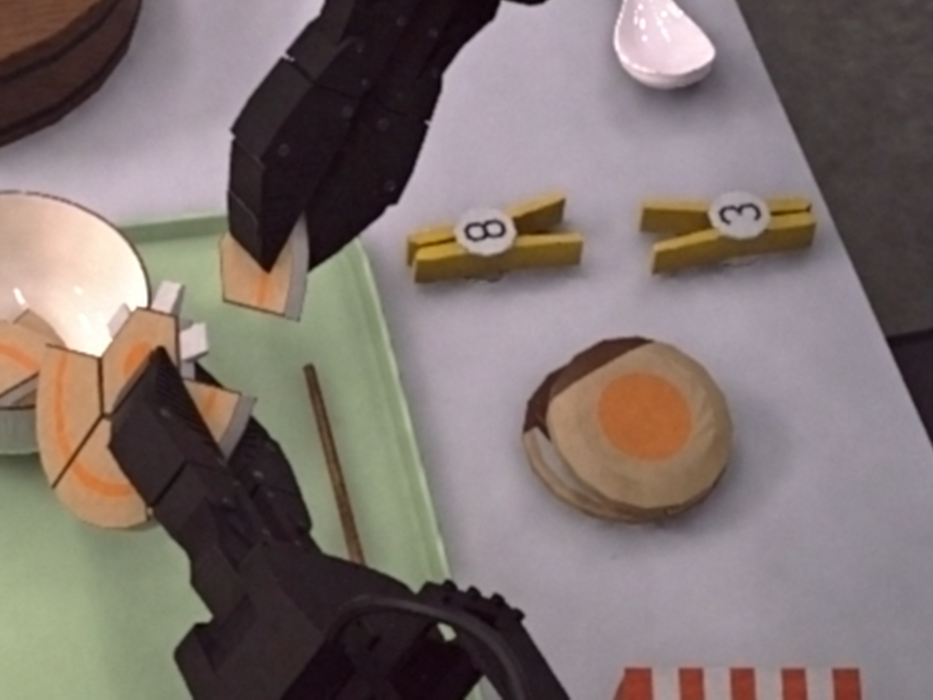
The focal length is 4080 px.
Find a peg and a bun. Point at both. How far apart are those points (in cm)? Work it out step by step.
Peg: at (726, 243), depth ≈ 177.2 cm
Bun: at (644, 398), depth ≈ 169.3 cm
Offset in the image plane ≈ 7.6 cm
Depth offset = 177.2 − 169.3 = 7.9 cm
Total distance = √(offset in the image plane² + depth offset²) = √(7.6² + 7.9²) = 11.0 cm
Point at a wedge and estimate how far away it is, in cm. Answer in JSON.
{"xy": [268, 299], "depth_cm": 152.1}
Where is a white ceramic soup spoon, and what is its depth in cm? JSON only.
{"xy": [659, 35], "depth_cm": 186.5}
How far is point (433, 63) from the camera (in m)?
1.518
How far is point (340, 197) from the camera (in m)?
1.524
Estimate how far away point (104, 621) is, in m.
1.648
